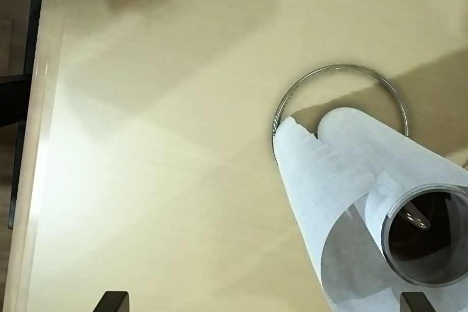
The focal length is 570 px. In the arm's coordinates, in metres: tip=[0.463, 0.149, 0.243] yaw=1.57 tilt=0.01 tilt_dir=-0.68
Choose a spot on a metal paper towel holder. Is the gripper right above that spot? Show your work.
Metal paper towel holder: pixel (287, 95)
Going straight down, the gripper lands at: (264, 143)
Offset right in the image ≈ 0.020 m
Offset up in the image ≈ 0.045 m
Image right, in the arm's axes = (cos(yaw), sin(yaw)) = (cos(1.57), sin(1.57)) = (0.001, 1.000)
Image up, in the arm's axes = (-sin(yaw), cos(yaw)) = (-1.000, 0.001)
Move = offset right × image right + offset up × image up = 0.020 × (0.001, 1.000) + 0.045 × (-1.000, 0.001) = (-0.045, 0.020) m
New position = tip + move = (0.463, 0.149) + (-0.045, 0.020) = (0.418, 0.169) m
Distance to move = √((-0.045)² + 0.020²) = 0.049 m
Lined up (within 0.02 m)? 0.049 ≥ 0.02, so no
